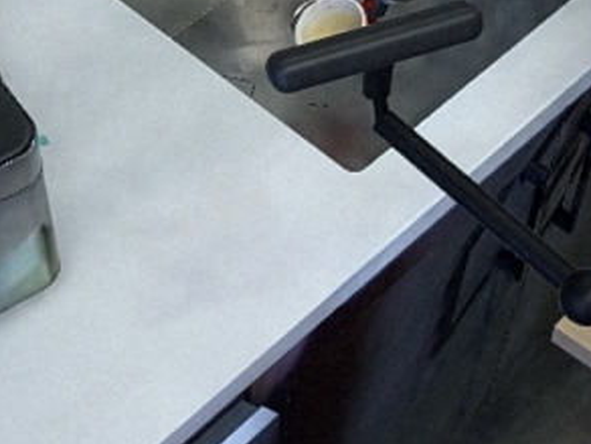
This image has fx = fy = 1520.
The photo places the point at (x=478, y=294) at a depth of 6.5 ft.
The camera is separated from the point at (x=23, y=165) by 4.6 ft.
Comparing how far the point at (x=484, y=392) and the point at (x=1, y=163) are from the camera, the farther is the point at (x=484, y=392).
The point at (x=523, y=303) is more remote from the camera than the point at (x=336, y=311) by 1.8 ft.
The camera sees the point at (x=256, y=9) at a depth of 6.7 ft.
